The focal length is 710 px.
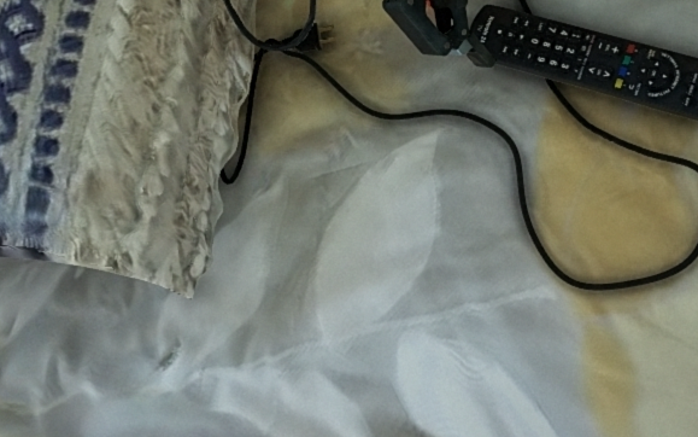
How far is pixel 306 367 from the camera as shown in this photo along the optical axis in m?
0.622

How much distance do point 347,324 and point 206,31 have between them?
0.276 metres

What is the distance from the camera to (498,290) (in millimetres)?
597

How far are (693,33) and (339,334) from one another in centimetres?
39.9

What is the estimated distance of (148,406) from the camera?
644 mm

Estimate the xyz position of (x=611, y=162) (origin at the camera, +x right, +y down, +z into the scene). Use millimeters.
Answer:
(224, -48, 599)

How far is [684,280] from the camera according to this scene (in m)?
0.566

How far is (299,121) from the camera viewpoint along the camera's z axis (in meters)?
0.665

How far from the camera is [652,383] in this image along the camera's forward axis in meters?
0.555

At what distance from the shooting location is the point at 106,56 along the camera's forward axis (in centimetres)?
57.4

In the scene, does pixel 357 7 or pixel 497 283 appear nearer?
pixel 497 283

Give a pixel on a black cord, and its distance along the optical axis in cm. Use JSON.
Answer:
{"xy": [309, 42], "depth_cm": 67.1}

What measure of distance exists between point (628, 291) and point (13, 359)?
1.804ft

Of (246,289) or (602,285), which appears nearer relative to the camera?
(602,285)

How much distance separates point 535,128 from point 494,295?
15.1 centimetres

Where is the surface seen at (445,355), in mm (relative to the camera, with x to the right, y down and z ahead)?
(80, 113, 596)

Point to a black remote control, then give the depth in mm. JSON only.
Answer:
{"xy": [633, 80], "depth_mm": 585}

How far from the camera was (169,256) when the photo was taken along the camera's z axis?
58.0cm

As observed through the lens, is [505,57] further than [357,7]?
No
